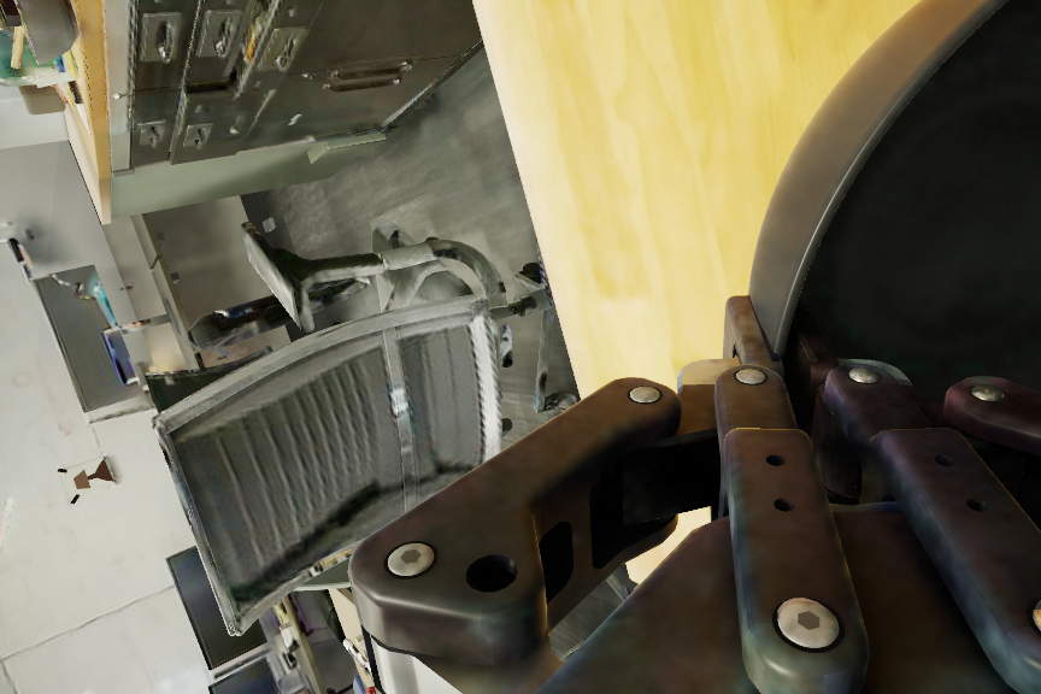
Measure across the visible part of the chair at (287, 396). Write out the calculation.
Actual size ≈ 71.9 cm
Edge pixels: (171, 479), (486, 256)
Size in the image = sqrt((486 - 171)^2 + (479 - 256)^2) = 386 px
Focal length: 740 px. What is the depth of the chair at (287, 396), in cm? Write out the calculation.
Depth = focal length * actual size / size in the image = 740 * 71.9 / 386 = 137.8 cm
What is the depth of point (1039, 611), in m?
0.073
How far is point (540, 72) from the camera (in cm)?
56.8
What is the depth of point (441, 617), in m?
0.081
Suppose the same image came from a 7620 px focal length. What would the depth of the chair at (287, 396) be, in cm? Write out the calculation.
Depth = focal length * actual size / size in the image = 7620 * 71.9 / 386 = 1419.4 cm
